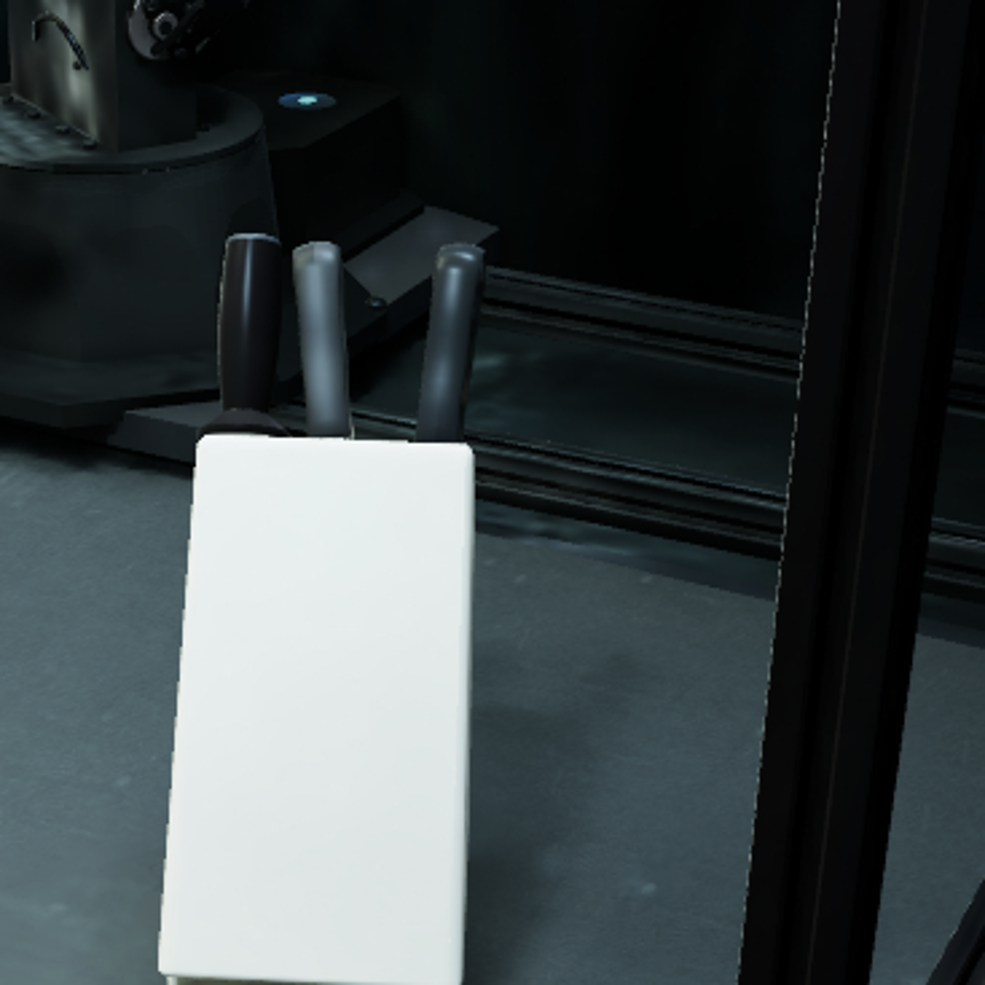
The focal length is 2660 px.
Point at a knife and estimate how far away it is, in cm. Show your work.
Location: (441, 369)
Opposite edges: (440, 442), (463, 244)
Apparent size = sqrt((463 - 440)^2 + (442 - 244)^2) = 199 px
True size: about 5.1 cm
Distance = focal length * true size / apparent size = 2660 * 5.1 / 199 = 68.2 cm
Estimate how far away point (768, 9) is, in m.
1.022
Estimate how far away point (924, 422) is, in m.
0.421
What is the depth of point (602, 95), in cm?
108.5
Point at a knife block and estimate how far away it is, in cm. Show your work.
Location: (328, 634)
Opposite edges: (177, 717), (469, 731)
Apparent size = sqrt((469 - 177)^2 + (731 - 717)^2) = 292 px
True size: about 7.3 cm
Distance = focal length * true size / apparent size = 2660 * 7.3 / 292 = 66.5 cm
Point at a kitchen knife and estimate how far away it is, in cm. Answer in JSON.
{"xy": [315, 280], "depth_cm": 67.5}
